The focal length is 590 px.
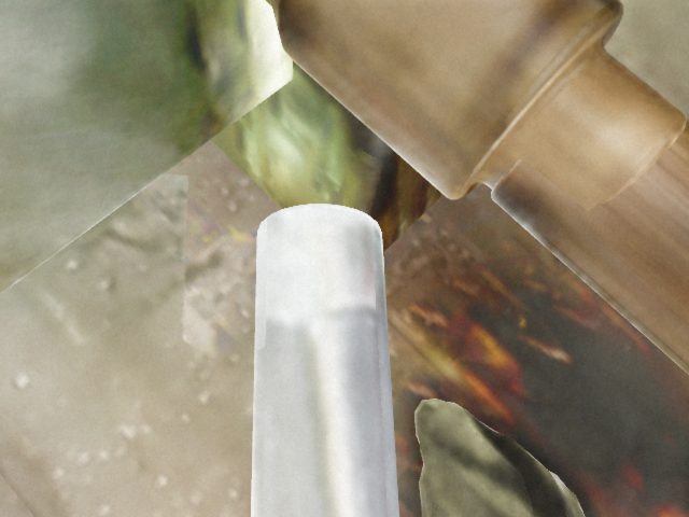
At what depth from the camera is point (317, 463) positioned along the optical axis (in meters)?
0.083

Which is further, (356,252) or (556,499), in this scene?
(556,499)

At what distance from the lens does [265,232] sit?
0.101 metres

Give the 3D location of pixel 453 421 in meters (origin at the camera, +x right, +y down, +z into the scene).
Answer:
(0.036, 0.053, 0.194)

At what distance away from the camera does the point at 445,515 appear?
0.185m

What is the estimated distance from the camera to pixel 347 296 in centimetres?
9.3

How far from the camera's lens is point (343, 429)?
8.5cm

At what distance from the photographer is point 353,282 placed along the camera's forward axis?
0.094m

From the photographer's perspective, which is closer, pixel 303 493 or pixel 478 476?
pixel 303 493

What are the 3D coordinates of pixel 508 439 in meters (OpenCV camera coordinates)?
(0.055, 0.061, 0.200)

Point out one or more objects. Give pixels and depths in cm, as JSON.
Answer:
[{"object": "round bar", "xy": [310, 378], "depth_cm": 8.8}]

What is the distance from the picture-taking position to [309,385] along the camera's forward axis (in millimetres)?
87

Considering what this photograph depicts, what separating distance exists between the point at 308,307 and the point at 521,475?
13.3 centimetres

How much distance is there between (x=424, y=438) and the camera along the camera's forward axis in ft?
0.645

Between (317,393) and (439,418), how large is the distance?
0.118m

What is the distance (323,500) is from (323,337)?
0.075ft
